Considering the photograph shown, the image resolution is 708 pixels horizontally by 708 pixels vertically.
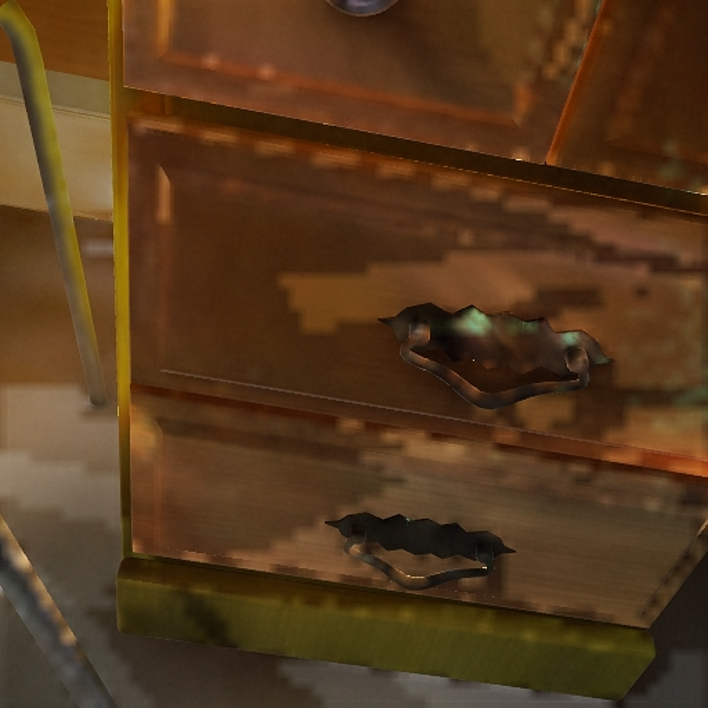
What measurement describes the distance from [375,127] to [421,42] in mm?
39

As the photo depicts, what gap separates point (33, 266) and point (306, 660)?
0.561m

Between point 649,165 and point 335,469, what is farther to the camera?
point 335,469

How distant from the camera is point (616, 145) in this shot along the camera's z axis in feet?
0.978

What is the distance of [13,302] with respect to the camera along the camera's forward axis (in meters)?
0.802

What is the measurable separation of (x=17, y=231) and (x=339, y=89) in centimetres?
74.0

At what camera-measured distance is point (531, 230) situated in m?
0.323

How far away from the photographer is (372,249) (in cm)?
32.8

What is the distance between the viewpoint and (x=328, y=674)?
0.538m

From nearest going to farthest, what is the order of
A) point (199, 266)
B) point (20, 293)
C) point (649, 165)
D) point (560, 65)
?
point (560, 65) → point (649, 165) → point (199, 266) → point (20, 293)

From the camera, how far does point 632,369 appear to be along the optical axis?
36.1cm

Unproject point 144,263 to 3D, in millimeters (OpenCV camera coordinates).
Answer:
(-96, -42, 344)

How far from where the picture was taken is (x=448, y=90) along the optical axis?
285 millimetres

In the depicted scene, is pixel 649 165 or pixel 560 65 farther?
pixel 649 165

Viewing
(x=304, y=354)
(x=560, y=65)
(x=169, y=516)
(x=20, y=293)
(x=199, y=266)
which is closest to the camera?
(x=560, y=65)

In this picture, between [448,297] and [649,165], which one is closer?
[649,165]

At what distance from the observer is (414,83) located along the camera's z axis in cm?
28.4

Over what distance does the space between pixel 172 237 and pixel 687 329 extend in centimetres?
23.8

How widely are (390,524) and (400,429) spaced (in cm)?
6.6

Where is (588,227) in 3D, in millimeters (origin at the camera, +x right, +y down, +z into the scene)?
(101, -54, 322)

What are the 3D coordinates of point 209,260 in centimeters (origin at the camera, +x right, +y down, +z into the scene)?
(-6.5, -4.2, 33.6)

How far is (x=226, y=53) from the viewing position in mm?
281

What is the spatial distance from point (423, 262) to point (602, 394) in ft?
0.388
